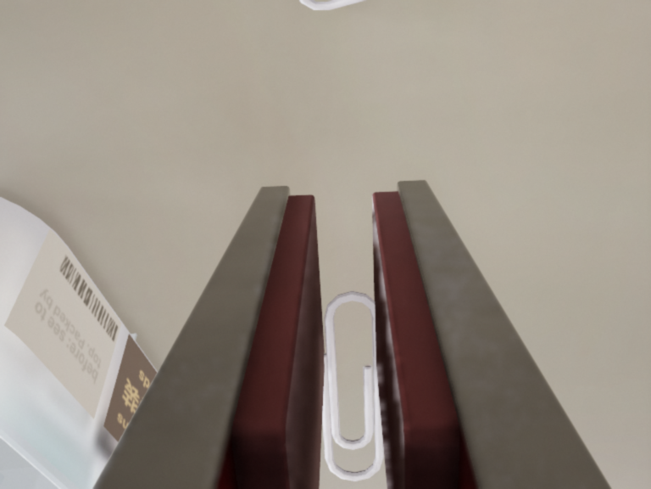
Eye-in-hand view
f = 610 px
[request] For this image, determine the depth of the spot at x=201, y=465. In centimeters, please.
[reply] 3.1cm
[request] Quick one: depth of the spot at x=437, y=383 (centimeters)?
[reply] 3.7cm
[request] the camera and the spot at x=70, y=302 less than 5cm apart?
[reply] no
[request] With the spot at x=377, y=203 as zero, what's the depth of the spot at x=68, y=298 (centimeters)?
[reply] 4.3cm
[request] Depth to the spot at x=58, y=469, please. In centimeters, please.
[reply] 10.0cm
[request] So how far is the spot at x=437, y=383 from the spot at x=68, y=298 (centimeters)?
[reply] 9.0cm
[request] Determine the distance from the spot at x=377, y=203 to the spot at x=201, y=465. In centimeters, please.
[reply] 4.1cm
